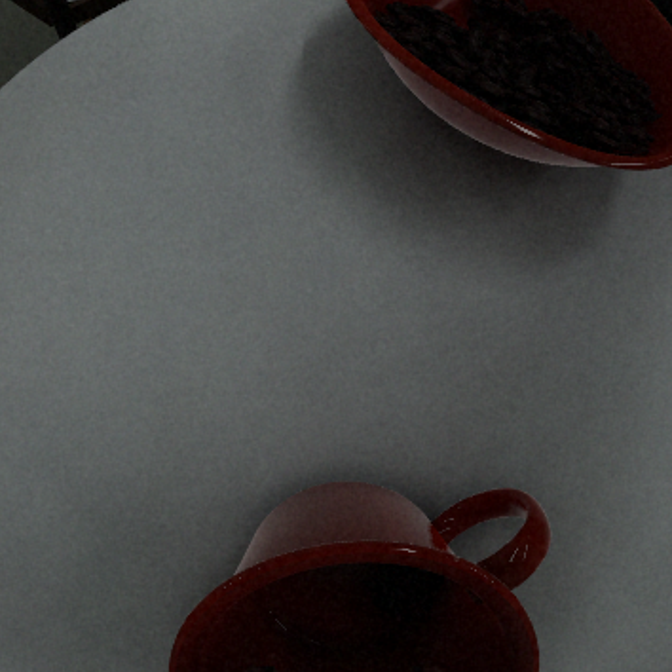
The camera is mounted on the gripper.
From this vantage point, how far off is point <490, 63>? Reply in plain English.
15.0 cm or so.
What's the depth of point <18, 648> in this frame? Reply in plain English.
Its depth is about 14.2 cm.
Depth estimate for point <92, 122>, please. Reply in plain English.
About 17.3 cm.
